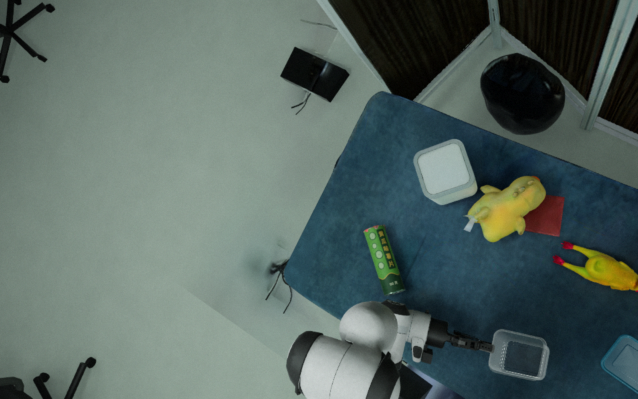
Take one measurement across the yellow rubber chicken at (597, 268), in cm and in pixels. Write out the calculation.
True span ≈ 7.9 cm
Opposite edges: (592, 281), (603, 253)
Apparent span = √((603 - 592)² + (281 - 253)²) = 30 px
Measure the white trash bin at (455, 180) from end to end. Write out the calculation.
True span ≈ 14.1 cm
Opposite edges: (419, 181), (470, 164)
Apparent span = √((470 - 419)² + (181 - 164)²) = 54 px
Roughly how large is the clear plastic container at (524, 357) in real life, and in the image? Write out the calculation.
True span ≈ 11.5 cm
Opposite edges: (514, 377), (524, 334)
Apparent span = √((524 - 514)² + (377 - 334)²) = 44 px
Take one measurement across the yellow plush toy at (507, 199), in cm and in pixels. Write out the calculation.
True span ≈ 19.6 cm
Opposite edges: (484, 238), (522, 176)
Apparent span = √((522 - 484)² + (238 - 176)²) = 73 px
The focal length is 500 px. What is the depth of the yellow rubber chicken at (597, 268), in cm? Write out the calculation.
Distance from the camera = focal length · true span / apparent span = 500 · 7.9 / 30 = 131.7 cm
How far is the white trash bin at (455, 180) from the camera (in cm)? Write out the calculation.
Distance from the camera = focal length · true span / apparent span = 500 · 14.1 / 54 = 130.6 cm
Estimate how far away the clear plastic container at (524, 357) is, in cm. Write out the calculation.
Distance from the camera = focal length · true span / apparent span = 500 · 11.5 / 44 = 130.7 cm
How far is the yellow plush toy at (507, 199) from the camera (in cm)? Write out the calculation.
Distance from the camera = focal length · true span / apparent span = 500 · 19.6 / 73 = 134.2 cm
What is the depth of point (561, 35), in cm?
164.3
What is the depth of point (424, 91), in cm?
206.7
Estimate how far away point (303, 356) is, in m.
0.921
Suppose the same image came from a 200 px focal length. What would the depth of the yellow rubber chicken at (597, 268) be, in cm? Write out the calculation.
Distance from the camera = focal length · true span / apparent span = 200 · 7.9 / 30 = 52.7 cm
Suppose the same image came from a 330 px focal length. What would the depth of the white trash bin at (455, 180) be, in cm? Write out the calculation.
Distance from the camera = focal length · true span / apparent span = 330 · 14.1 / 54 = 86.2 cm
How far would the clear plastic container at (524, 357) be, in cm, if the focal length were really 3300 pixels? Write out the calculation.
Distance from the camera = focal length · true span / apparent span = 3300 · 11.5 / 44 = 862.5 cm
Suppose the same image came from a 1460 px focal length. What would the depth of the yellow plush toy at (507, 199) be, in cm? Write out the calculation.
Distance from the camera = focal length · true span / apparent span = 1460 · 19.6 / 73 = 392.0 cm
